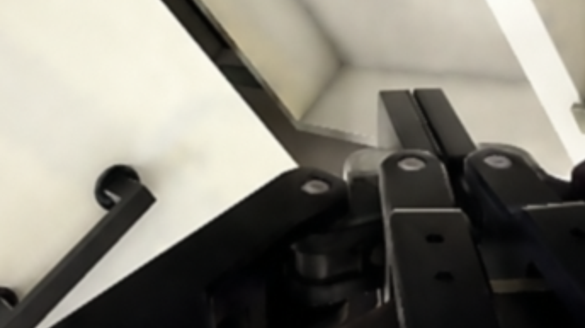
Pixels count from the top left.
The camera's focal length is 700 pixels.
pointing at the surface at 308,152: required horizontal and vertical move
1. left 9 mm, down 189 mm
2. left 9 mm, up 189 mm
1. left 9 mm, down 189 mm
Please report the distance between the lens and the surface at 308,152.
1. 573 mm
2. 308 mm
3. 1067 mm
1. 573 mm
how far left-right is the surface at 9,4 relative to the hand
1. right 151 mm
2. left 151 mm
2. left 151 mm
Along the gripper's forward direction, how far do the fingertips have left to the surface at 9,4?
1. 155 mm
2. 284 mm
1. 155 mm
